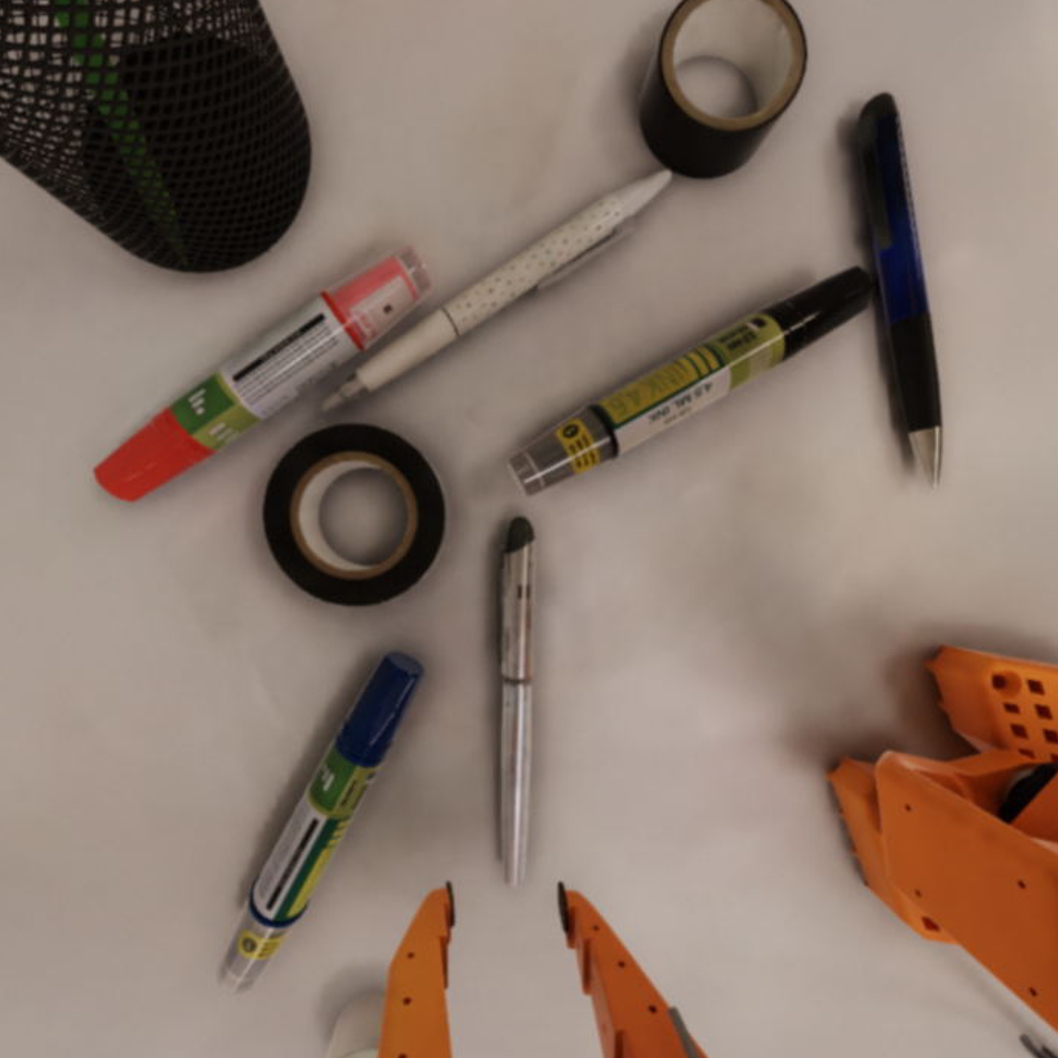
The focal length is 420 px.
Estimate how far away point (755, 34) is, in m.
0.138
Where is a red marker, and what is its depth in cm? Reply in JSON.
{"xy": [266, 363], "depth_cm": 13.5}
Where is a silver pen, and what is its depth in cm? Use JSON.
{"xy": [517, 768], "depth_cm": 14.9}
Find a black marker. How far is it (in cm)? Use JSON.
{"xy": [745, 345], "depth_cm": 13.3}
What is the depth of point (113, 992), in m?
0.165
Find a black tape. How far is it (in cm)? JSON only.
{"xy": [317, 562], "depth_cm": 14.1}
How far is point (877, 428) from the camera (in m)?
0.154
